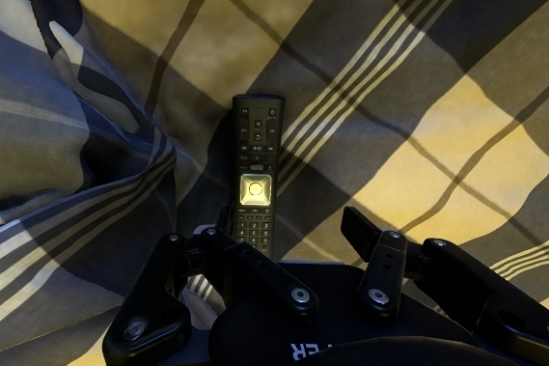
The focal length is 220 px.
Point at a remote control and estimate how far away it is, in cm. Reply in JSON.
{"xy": [251, 208], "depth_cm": 22.9}
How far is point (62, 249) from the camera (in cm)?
10.5
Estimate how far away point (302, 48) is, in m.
0.202
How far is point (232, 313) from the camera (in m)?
0.070
